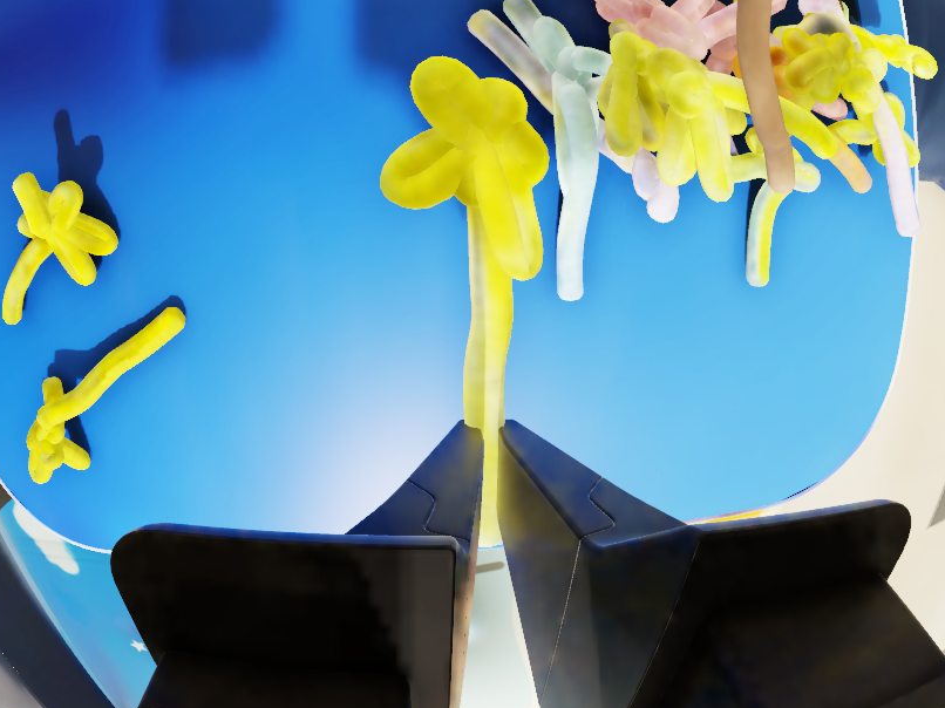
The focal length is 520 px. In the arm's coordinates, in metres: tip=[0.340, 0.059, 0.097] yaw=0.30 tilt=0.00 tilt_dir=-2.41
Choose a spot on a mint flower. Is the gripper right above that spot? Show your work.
Mint flower: pixel (580, 161)
Where the gripper would land: (469, 362)
Offset right in the image: about 0.027 m
Offset up in the image: about 0.060 m
Image right, in the arm's axes = (cos(yaw), sin(yaw)) = (cos(0.30), sin(0.30)) = (0.955, 0.296)
Image up, in the arm's axes = (-sin(yaw), cos(yaw)) = (-0.296, 0.955)
Move = offset right * image right + offset up * image up = 0.027 * (0.955, 0.296) + 0.060 * (-0.296, 0.955) = (0.008, 0.065) m
Target = tip + move = (0.340, 0.059) + (0.008, 0.065) = (0.348, 0.124) m
Length of the move = sqrt(0.008^2 + 0.065^2) = 0.065 m
Lined up (within 0.02 m)? 0.065 >= 0.02, so no
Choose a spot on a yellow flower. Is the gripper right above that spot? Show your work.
Yellow flower: pixel (67, 238)
Where the gripper would land: (469, 362)
Offset right in the image: about -0.121 m
Offset up in the image: about 0.046 m
Image right, in the arm's axes = (cos(yaw), sin(yaw)) = (cos(0.30), sin(0.30)) = (0.955, 0.296)
Image up, in the arm's axes = (-sin(yaw), cos(yaw)) = (-0.296, 0.955)
Move = offset right * image right + offset up * image up = -0.121 * (0.955, 0.296) + 0.046 * (-0.296, 0.955) = (-0.129, 0.008) m
Target = tip + move = (0.340, 0.059) + (-0.129, 0.008) = (0.211, 0.067) m
Length of the move = sqrt((-0.129)^2 + 0.008^2) = 0.129 m
Lined up (within 0.02 m)? 0.129 >= 0.02, so no
